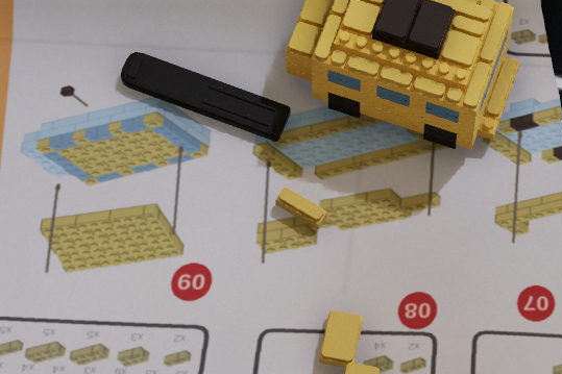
Query: Work out how long the flat black bar located at [233, 113] is. Give it in inches.
Result: 1.6 inches
